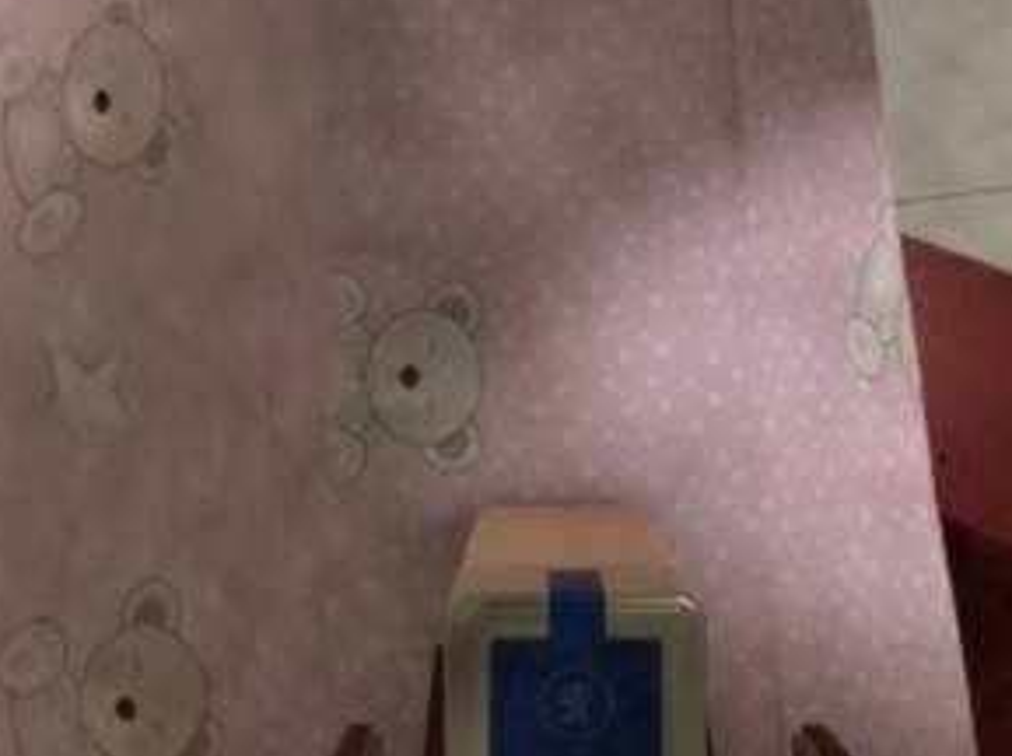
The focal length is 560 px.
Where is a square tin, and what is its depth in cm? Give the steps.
Location: (495, 530)
Edges: (466, 546), (661, 540)
Size in pixels = sqrt((661 - 466)**2 + (546 - 540)**2) = 195 px
Real size ~ 4.4 cm
Depth = focal length * real size / size in pixels = 560 * 4.4 / 195 = 12.6 cm
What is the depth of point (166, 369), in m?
0.160
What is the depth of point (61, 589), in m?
0.157
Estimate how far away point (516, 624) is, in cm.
10.0
